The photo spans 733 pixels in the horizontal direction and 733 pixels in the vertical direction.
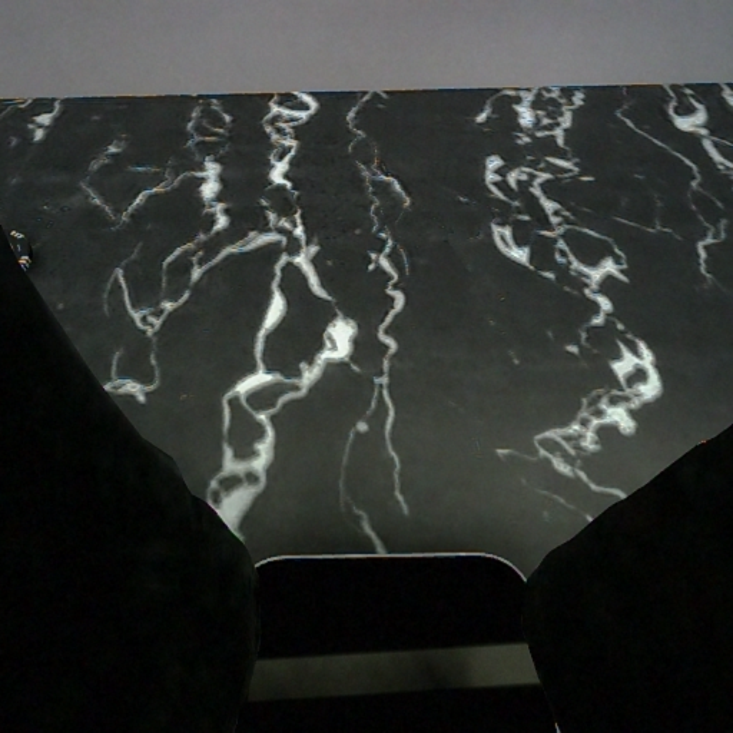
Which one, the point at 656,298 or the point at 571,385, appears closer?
the point at 571,385

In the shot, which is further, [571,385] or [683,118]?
[683,118]

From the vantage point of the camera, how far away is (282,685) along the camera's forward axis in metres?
0.110

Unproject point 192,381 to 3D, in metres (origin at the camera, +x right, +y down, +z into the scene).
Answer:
(-0.060, 0.005, 0.181)

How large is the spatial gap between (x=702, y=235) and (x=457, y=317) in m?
0.121

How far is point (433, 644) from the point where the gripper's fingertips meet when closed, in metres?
0.042

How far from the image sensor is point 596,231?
229mm

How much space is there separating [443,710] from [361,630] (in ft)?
0.074

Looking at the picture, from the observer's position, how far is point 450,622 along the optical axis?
117mm

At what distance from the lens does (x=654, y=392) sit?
0.179 meters

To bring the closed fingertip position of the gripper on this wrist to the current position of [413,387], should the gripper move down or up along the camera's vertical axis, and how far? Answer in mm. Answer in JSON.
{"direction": "up", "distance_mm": 23}

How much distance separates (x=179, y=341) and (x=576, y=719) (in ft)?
0.546

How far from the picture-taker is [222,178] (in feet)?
0.823

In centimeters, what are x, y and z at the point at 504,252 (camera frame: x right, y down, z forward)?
(5.8, -4.8, 22.0)

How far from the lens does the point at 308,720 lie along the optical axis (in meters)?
0.107

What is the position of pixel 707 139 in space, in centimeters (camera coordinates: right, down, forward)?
(17.8, -11.8, 27.2)

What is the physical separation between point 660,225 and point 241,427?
19.9 cm

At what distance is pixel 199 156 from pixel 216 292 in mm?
97

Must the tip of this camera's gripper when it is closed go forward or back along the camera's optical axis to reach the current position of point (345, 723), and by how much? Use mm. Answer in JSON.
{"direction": "forward", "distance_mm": 19}

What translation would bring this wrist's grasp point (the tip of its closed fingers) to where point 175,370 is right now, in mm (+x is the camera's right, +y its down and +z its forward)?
(-71, -29, 96)

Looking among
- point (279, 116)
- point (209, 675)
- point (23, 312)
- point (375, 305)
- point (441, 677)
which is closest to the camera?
point (23, 312)

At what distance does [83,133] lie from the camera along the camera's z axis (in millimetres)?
274

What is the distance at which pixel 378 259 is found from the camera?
8.57 inches

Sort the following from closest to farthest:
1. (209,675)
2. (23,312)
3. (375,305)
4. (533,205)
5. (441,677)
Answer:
(23,312)
(209,675)
(441,677)
(375,305)
(533,205)

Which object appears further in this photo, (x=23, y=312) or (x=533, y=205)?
(x=533, y=205)

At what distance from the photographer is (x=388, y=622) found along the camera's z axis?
0.117 meters
